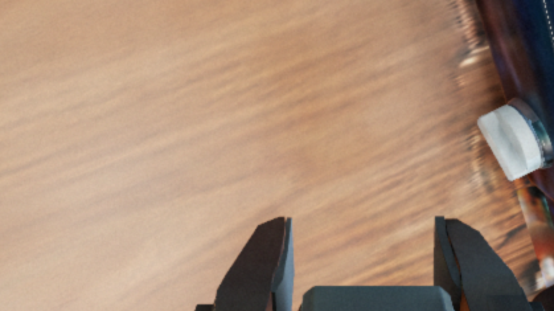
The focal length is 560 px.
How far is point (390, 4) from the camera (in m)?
0.21
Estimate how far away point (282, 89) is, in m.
0.21
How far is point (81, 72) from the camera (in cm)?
19.5
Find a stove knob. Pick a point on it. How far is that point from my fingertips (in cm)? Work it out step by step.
Where the fingertips would meet: at (362, 246), depth ≈ 18.0 cm
Stove knob: at (514, 152), depth ≈ 21.6 cm
Ahead = object depth − fingertip depth = 21.6 − 18.0 = 3.6 cm
Right of the fingertips ≈ 5.9 cm
Down from the fingertips ≈ -2.8 cm
Total distance = √(ahead² + right² + down²) = √(3.6² + 5.9² + (-2.8)²) = 7.5 cm
